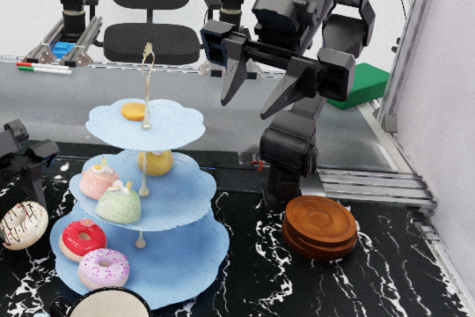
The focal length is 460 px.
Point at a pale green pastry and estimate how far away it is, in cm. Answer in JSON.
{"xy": [110, 205], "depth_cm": 57.0}
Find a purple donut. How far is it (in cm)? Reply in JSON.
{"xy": [105, 275], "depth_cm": 59.8}
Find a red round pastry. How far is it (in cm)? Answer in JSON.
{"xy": [89, 237], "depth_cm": 68.2}
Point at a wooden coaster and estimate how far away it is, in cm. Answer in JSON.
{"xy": [339, 230], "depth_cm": 71.1}
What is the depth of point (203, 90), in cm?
119.9
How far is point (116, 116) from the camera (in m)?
0.640
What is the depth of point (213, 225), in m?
0.729
